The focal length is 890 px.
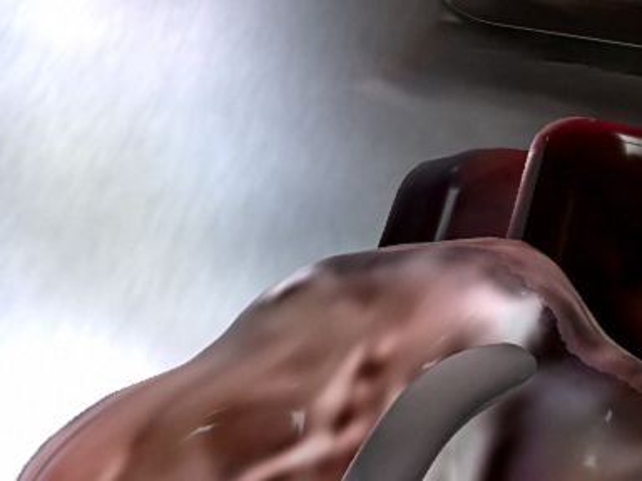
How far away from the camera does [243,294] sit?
337mm

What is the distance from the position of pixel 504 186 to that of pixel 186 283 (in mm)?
132

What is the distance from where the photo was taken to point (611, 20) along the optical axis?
37.5cm

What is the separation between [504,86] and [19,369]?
230 mm

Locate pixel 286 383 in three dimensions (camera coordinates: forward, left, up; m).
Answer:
(0.159, 0.006, -0.026)

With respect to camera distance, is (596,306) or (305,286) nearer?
(305,286)

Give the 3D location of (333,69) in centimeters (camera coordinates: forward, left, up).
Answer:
(39.6, -0.6, 7.6)

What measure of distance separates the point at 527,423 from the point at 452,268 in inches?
1.41

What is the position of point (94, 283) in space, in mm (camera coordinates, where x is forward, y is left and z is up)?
(342, 87, -16)

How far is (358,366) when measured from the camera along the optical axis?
153 millimetres

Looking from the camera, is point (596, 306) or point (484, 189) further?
point (484, 189)

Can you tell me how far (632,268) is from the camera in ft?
0.776

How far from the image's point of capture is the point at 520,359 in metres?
0.134

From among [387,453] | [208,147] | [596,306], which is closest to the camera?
[387,453]

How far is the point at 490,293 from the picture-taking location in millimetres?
153

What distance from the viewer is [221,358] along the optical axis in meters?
0.182

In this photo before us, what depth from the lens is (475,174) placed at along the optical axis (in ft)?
0.903

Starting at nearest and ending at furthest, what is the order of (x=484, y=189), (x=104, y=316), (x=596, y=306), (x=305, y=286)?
(x=305, y=286) → (x=596, y=306) → (x=484, y=189) → (x=104, y=316)

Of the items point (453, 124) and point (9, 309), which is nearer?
point (9, 309)

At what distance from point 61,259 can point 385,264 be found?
20.5 centimetres

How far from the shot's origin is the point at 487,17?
0.392 metres

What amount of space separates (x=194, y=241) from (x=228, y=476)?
212 millimetres

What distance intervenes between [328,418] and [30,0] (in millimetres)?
341
